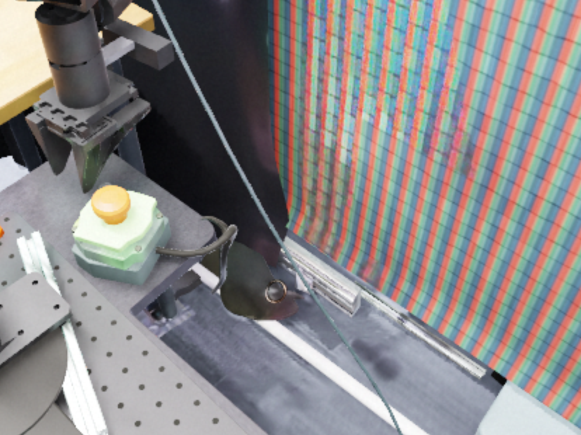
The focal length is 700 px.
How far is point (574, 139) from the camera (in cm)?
100.5
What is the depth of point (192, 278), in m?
1.74
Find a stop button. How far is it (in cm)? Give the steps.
Pixel: (129, 230)
Endpoints: (95, 277), (143, 193)
Apparent size = √((143 − 95)² + (277 − 193)²) = 97 px
Real size ≈ 10.5 cm
Distance from the camera = focal length × real size ÷ apparent size = 700 × 10.5 ÷ 97 = 75.8 cm
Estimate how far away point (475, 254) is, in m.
1.28
